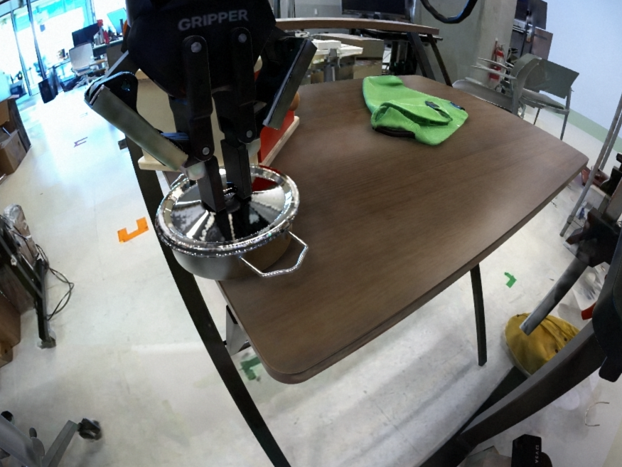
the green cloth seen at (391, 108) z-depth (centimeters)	36.3
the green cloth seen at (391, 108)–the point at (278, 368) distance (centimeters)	33.0
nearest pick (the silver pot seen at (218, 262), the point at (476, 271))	silver pot seen at (218, 262)
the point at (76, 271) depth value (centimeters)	109.4
